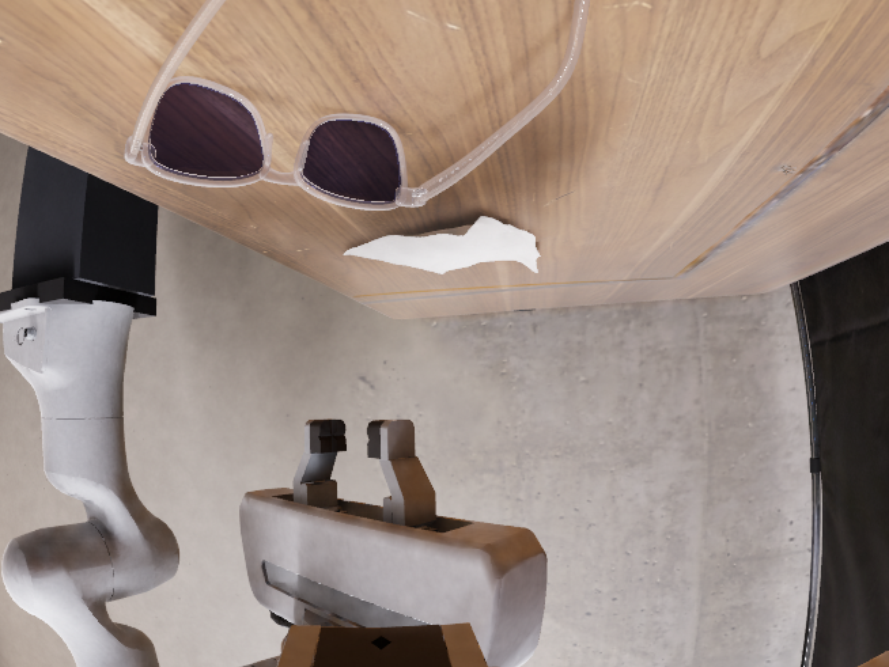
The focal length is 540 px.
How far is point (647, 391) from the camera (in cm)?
88.1
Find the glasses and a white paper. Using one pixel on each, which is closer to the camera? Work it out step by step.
Glasses: pixel (215, 127), depth ≈ 21.5 cm
White paper: pixel (487, 239), depth ≈ 48.5 cm
Depths: 21.5 < 48.5
Closer to the camera: glasses
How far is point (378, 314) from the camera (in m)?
1.035
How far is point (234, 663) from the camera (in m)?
1.087
